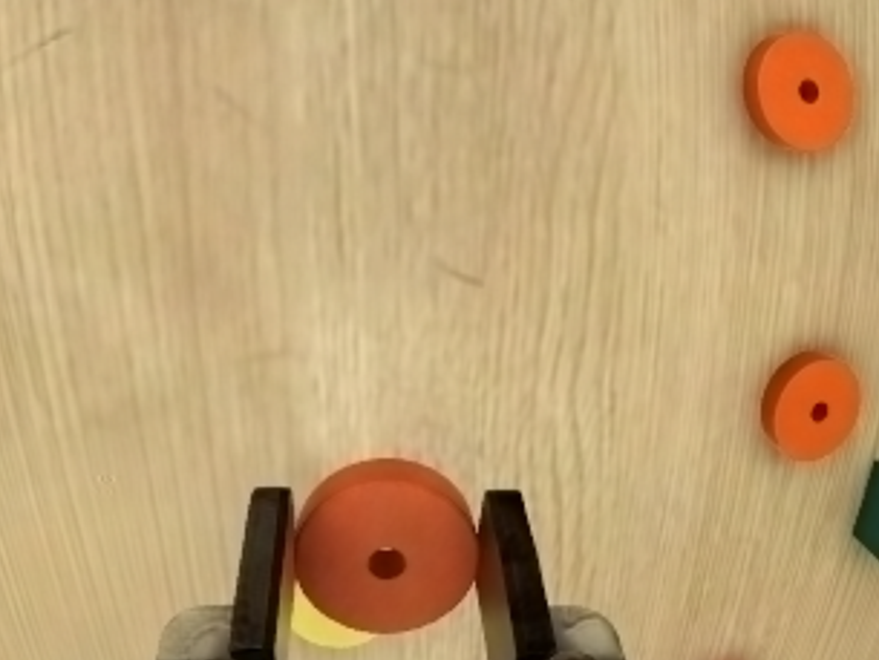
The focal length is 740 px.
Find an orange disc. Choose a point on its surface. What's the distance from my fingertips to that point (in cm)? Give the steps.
Where the fingertips would meet: at (386, 517), depth ≈ 14.2 cm
Orange disc: at (381, 511), depth ≈ 13.5 cm
Ahead = object depth - fingertip depth = 13.5 - 14.2 = -0.7 cm
Right of the fingertips ≈ -0.1 cm
Down from the fingertips ≈ -0.2 cm
Total distance = √(ahead² + right² + down²) = √((-0.7)² + (-0.1)² + (-0.2)²) = 0.7 cm
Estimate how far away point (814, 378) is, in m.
0.20
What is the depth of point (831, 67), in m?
0.17
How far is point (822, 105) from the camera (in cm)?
17.1
